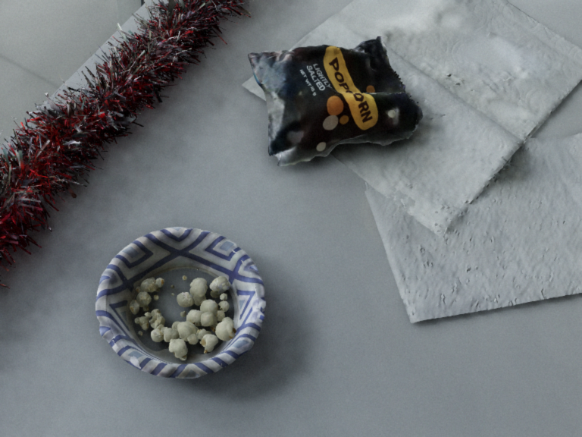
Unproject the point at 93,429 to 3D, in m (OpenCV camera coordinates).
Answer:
(-0.167, 0.179, 0.699)

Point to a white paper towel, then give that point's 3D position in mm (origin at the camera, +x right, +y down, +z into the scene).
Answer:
[529, 207], at (252, -12, 873)

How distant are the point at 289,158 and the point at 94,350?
27.7 centimetres

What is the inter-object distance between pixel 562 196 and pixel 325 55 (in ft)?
0.972

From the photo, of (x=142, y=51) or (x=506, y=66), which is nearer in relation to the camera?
(x=142, y=51)

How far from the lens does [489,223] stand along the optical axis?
0.856 m

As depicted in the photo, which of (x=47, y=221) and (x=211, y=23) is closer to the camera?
(x=47, y=221)

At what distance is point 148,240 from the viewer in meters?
0.763

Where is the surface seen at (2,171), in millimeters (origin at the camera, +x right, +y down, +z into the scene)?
(-268, -44, 769)

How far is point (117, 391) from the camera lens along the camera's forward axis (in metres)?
0.720

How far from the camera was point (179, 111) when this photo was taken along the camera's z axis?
0.890m

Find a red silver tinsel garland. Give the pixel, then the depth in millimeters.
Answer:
[137, 70], 839 millimeters

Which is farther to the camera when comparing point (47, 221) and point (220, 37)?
point (220, 37)

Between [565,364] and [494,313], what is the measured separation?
80mm

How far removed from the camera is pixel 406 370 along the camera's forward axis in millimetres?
763

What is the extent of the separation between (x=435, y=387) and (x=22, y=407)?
1.198ft

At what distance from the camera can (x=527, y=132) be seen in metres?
0.931

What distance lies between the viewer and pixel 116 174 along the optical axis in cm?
83.8

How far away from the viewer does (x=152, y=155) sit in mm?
855

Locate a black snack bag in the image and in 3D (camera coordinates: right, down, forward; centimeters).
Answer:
(359,105), at (7.1, -11.8, 86.0)
